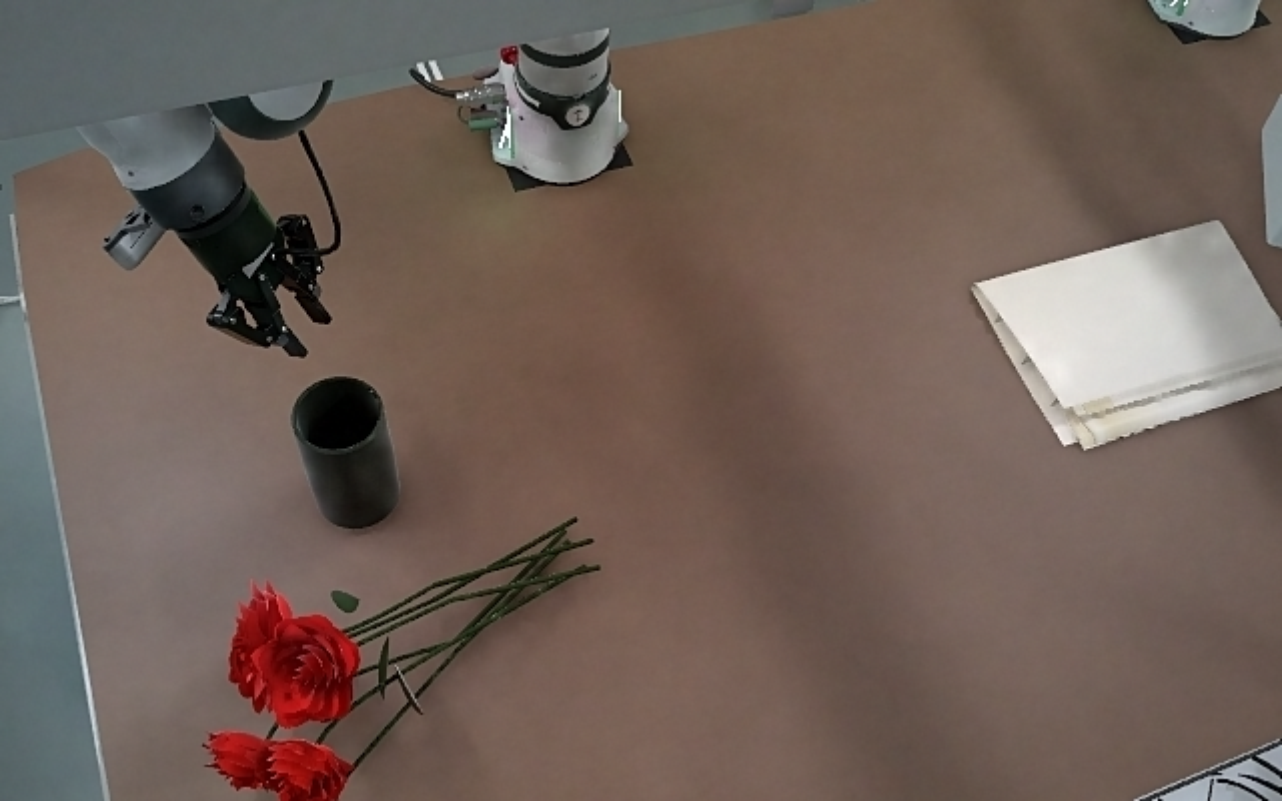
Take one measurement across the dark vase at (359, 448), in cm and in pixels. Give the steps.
True span ≈ 9.2 cm
Endpoints: (302, 464), (392, 440)
Span in pixels = √((392 - 302)² + (464 - 440)²) = 93 px
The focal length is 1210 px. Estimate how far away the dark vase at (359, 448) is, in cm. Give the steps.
Depth = focal length · true span / span in pixels = 1210 · 9.2 / 93 = 119.7 cm
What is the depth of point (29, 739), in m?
1.879
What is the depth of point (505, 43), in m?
0.074
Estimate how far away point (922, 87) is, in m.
1.747
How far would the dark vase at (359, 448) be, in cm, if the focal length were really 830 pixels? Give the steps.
Depth = focal length · true span / span in pixels = 830 · 9.2 / 93 = 82.1 cm
